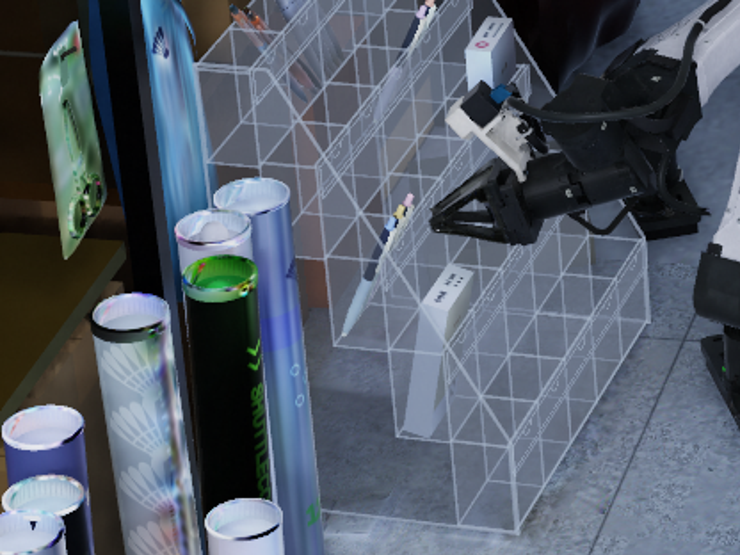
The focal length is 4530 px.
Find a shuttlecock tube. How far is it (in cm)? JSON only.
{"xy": [169, 518], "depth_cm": 397.8}
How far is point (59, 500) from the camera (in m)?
3.688
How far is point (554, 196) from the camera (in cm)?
417.2
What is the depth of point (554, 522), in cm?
432.8
